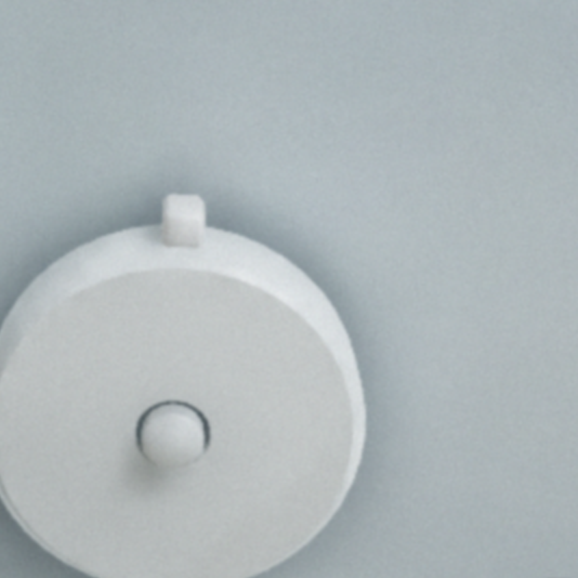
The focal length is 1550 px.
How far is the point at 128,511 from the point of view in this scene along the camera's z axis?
0.234 meters

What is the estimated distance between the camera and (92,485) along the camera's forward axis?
0.760 feet

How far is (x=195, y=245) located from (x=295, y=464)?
37 millimetres

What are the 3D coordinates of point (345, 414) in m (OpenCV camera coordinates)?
(0.008, 0.018, 0.229)

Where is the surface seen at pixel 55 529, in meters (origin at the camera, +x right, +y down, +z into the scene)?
(-0.035, 0.036, 0.234)

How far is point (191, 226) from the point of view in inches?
8.63

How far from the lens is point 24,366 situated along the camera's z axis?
0.732 ft

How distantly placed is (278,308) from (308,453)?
2.4cm

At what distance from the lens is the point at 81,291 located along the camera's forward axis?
21.9 cm

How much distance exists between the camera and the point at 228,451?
23.1 cm

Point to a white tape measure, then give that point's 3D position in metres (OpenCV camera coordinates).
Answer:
(85,384), at (-0.029, 0.014, 0.225)

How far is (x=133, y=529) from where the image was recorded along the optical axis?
0.771 ft

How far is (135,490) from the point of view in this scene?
0.762ft

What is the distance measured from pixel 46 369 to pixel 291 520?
44mm

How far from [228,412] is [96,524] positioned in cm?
2.7
